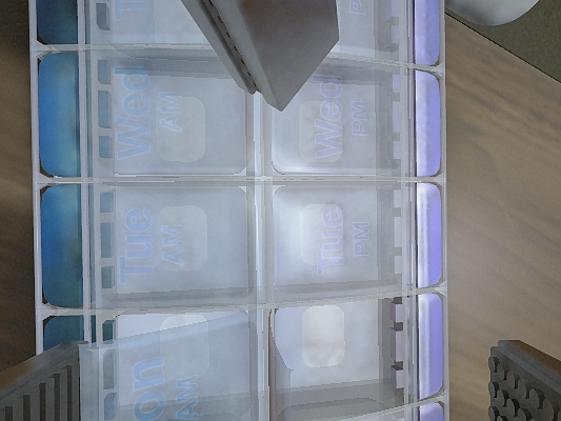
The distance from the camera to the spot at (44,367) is 8 cm.
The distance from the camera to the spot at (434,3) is 12 cm.
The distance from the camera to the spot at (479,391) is 15 cm.
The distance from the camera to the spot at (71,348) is 9 cm.
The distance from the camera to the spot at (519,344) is 9 cm.
